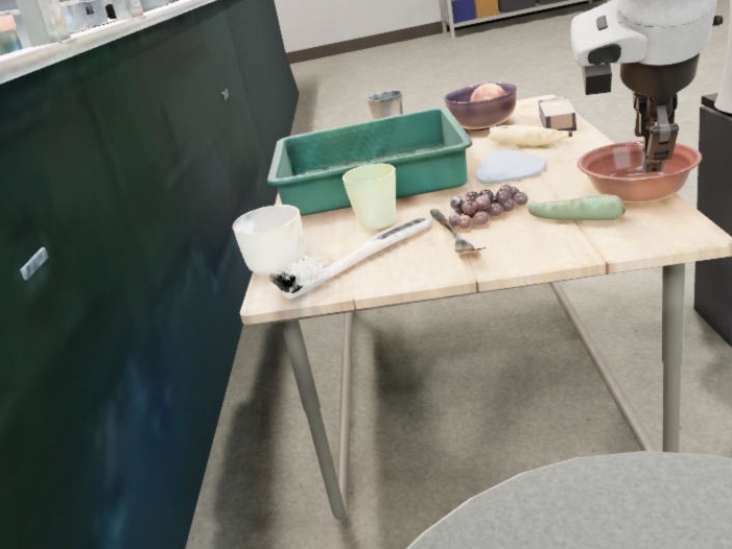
[request] Estimate depth: the light green cup at (376, 203). Use a full sentence.
[reply] The image puts the light green cup at (376, 203) at a depth of 94.9 centimetres.
[request] Range to point (537, 521)? Use a full sentence.
[reply] The range from the camera to point (537, 521) is 38.6 centimetres.
[request] Hey, which is nearer the camera, point (394, 248) or point (674, 53)? Use a full sentence.
[reply] Between point (394, 248) and point (674, 53), the one closer to the camera is point (674, 53).
